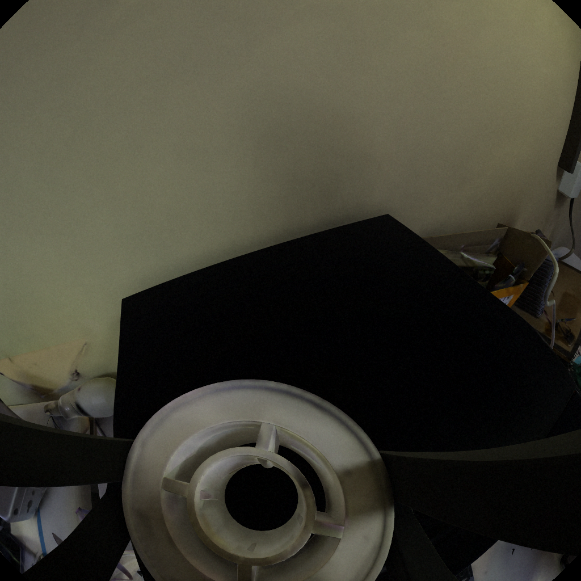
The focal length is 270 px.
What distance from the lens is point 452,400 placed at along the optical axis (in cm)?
10.4

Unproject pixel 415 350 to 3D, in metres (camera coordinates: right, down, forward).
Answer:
(0.064, 0.031, 0.126)

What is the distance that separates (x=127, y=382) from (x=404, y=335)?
15.3 cm

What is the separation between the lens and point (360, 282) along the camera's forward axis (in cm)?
16.5

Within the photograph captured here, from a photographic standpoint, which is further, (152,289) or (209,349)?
(152,289)

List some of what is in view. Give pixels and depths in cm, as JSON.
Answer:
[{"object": "cable", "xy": [548, 303], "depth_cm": 15.7}, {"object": "white spool", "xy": [193, 424], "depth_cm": 5.2}, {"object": "light bulb", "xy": [101, 394], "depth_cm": 23.1}]

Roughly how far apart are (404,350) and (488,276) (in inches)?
10.23

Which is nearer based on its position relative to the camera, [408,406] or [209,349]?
[408,406]

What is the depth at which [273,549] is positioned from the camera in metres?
0.036

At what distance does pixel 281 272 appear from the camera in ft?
0.585

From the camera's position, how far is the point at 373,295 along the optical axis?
0.156 metres

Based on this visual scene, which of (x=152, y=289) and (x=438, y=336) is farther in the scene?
(x=152, y=289)

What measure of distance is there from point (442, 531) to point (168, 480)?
103mm

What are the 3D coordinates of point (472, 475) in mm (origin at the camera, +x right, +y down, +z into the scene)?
(21, 21, 21)

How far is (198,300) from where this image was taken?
166 millimetres

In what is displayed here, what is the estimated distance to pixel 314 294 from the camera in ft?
0.529

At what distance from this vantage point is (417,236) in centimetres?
19.7

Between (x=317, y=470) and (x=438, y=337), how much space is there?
0.102m
